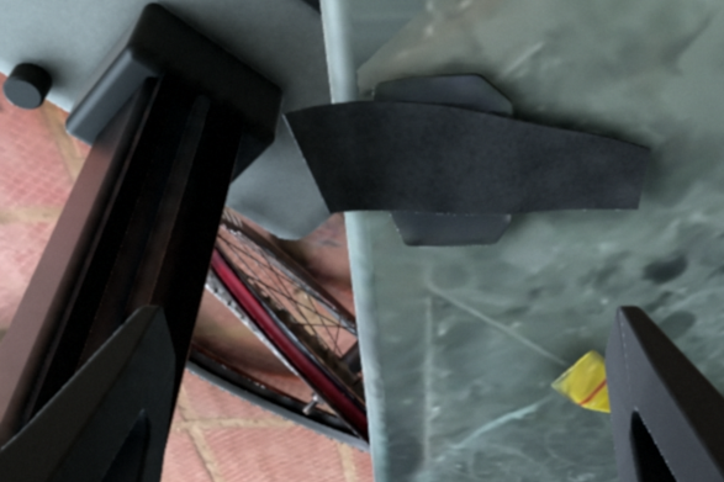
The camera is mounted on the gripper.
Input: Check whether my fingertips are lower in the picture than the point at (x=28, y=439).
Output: Nope.
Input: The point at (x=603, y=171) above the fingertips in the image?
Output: Yep.
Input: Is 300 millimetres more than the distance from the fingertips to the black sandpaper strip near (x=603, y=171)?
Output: Yep.
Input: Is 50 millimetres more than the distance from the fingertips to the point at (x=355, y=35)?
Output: Nope.
